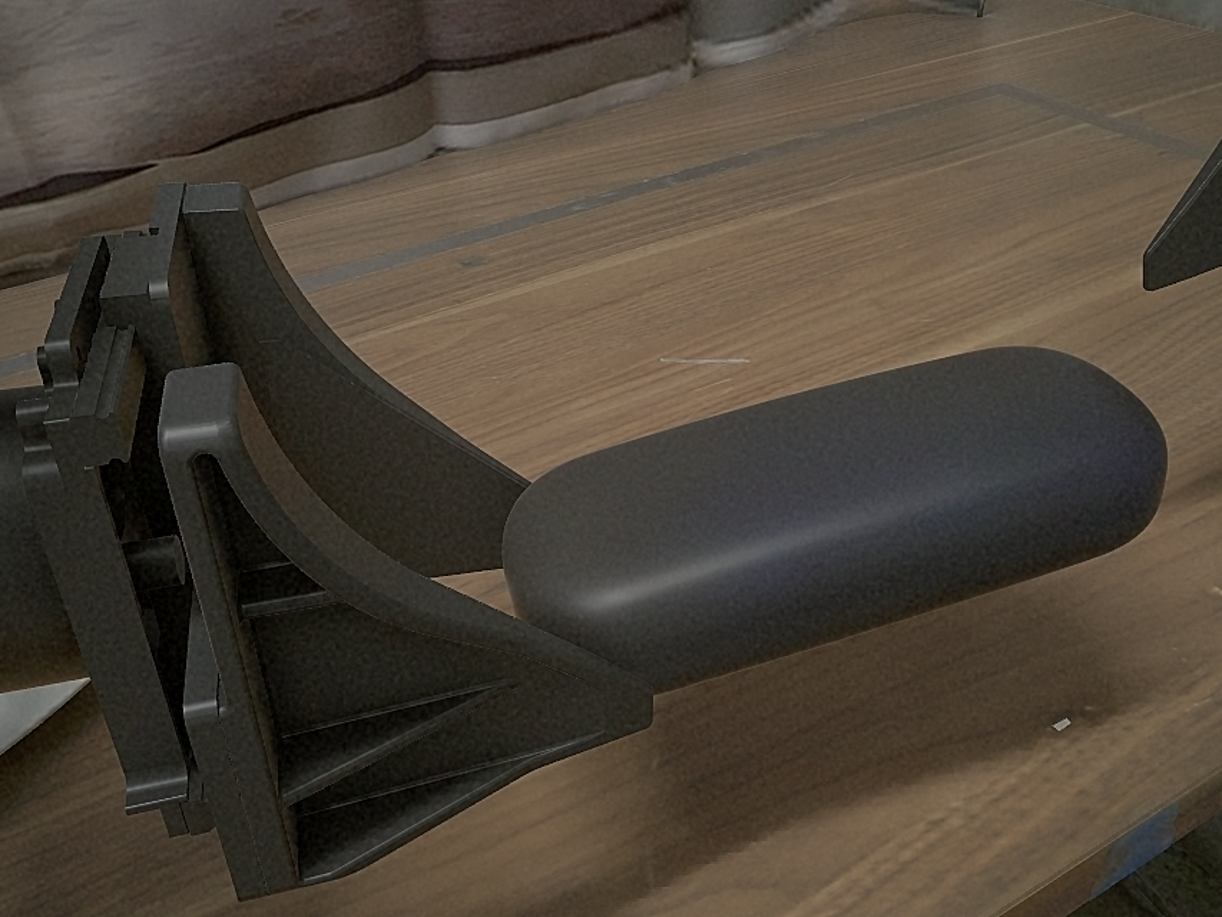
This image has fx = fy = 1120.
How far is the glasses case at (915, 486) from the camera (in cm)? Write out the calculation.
True size: about 15.5 cm
Edges: (512, 607), (1153, 415)
Size in the image = sqrt((1153 - 512)^2 + (607 - 415)^2) = 669 px
Depth = focal length * true size / size in the image = 1120 * 15.5 / 669 = 25.9 cm
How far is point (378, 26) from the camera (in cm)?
66.3
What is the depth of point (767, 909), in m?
0.281
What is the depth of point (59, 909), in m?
0.292
